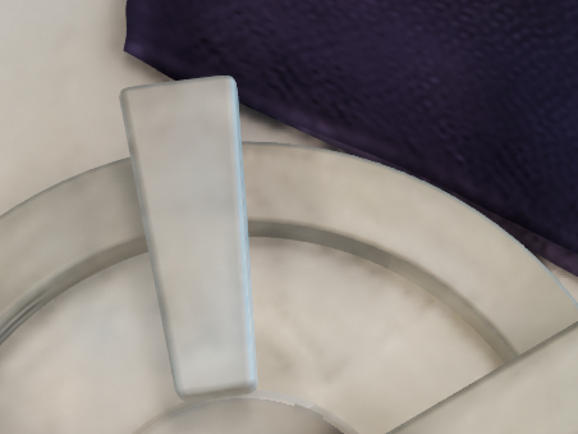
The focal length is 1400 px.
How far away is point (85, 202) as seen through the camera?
222mm

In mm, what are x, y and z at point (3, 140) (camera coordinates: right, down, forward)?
(-46, -12, 234)

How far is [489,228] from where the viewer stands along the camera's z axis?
0.220 meters

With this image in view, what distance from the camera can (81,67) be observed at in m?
0.237

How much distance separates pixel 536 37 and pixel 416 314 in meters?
0.050

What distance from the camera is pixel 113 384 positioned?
219mm

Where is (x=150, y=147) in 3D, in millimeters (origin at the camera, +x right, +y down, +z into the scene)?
(-20, -10, 208)

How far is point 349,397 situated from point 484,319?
2.4 cm

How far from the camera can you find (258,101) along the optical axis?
230mm

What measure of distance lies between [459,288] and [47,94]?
0.075 metres

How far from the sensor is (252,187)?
0.222 m

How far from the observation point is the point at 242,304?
0.663 feet

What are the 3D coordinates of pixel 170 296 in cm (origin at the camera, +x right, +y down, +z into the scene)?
(-1.7, 1.1, 20.2)

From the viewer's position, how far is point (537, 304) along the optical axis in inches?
8.51

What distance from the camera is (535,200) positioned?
0.735 ft
